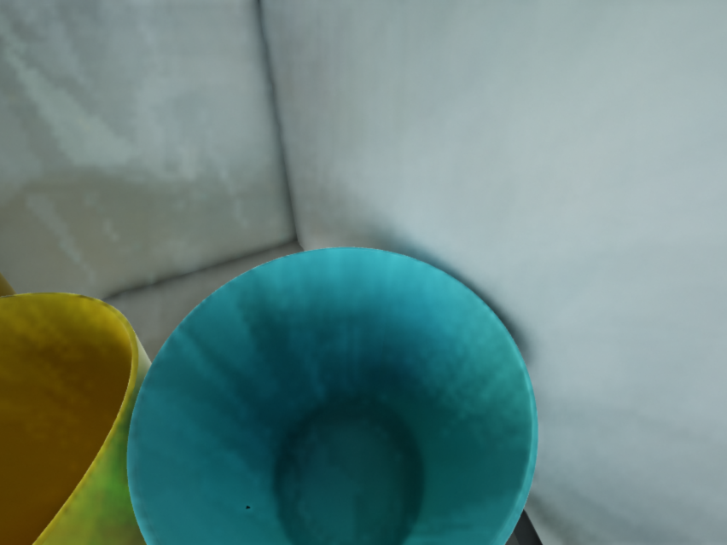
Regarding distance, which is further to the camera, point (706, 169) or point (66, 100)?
point (66, 100)

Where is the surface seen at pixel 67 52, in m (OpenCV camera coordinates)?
(-0.127, -0.095, 0.126)

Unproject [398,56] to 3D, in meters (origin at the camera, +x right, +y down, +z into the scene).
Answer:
(0.009, -0.057, 0.077)

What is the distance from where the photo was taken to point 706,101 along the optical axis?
3.5 cm

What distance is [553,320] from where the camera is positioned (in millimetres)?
62

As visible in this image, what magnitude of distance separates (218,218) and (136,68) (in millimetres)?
86

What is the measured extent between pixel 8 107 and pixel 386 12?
0.167 meters

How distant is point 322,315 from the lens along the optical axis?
0.103 metres

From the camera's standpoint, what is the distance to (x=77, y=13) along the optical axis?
0.122 meters

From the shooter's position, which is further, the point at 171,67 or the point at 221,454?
the point at 171,67

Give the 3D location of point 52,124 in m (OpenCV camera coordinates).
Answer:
(-0.144, -0.069, 0.135)

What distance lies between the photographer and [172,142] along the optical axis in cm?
16.2

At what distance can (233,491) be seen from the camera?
0.075m

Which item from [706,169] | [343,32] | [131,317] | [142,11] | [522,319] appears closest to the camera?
[706,169]

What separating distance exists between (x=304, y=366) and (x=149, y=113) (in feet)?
0.499

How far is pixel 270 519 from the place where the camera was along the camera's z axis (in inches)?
3.60

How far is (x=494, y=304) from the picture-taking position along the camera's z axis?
0.248 ft

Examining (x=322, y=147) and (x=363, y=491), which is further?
(x=322, y=147)

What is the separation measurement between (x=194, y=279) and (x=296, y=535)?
166mm

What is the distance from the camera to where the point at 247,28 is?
5.96 inches

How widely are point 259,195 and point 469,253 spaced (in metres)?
0.169

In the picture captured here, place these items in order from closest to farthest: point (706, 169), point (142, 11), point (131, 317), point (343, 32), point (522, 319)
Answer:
point (706, 169), point (522, 319), point (343, 32), point (142, 11), point (131, 317)
